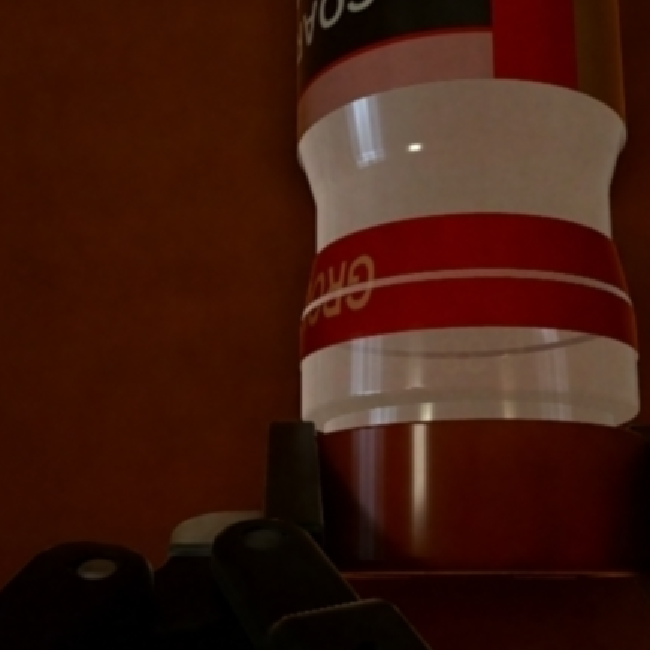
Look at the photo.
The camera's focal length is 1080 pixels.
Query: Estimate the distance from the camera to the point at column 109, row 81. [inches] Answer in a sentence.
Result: The point at column 109, row 81 sits about 8 inches away.
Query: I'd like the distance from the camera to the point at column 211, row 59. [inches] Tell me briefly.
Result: 8 inches from the camera.
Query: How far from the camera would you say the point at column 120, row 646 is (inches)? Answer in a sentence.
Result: I'd estimate 4 inches.
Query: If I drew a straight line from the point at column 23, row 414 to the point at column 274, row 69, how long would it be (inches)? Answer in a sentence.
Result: The distance is about 3 inches.
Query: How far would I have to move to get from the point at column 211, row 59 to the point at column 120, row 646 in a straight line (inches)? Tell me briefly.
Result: Approximately 5 inches.
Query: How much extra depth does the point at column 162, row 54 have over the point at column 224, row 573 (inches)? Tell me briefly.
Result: Around 4 inches deeper.
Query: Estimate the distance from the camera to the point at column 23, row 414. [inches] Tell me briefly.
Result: Looks like 8 inches.
